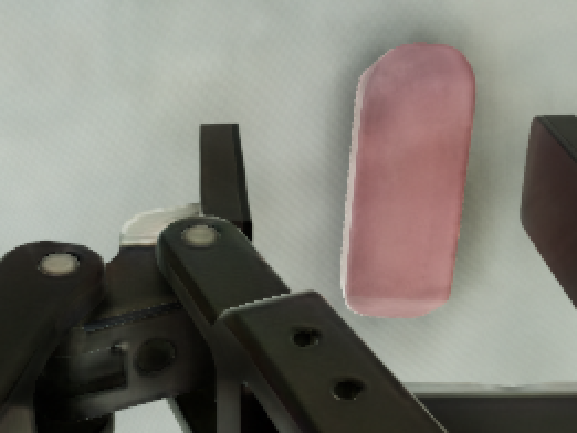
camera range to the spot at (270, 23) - 7.2 inches
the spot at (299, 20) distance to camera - 7.2 inches
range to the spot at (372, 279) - 7.6 inches
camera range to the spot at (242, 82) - 7.4 inches
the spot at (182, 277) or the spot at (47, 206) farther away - the spot at (47, 206)
